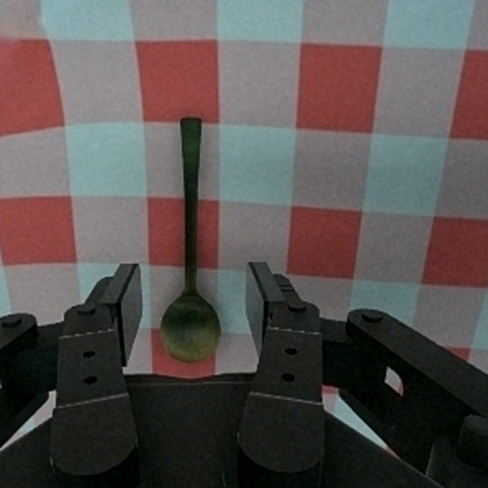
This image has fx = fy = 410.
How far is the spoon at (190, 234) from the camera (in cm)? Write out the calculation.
Actual size ≈ 13.8 cm
Edge pixels: (190, 116), (190, 363)
Size in pixels = 363 − 116 = 247 px
Distance from the camera = focal length × actual size / size in pixels = 410 × 13.8 / 247 = 22.9 cm
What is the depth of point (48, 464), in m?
0.07
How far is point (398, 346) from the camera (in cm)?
9.4
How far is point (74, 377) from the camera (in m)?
0.08
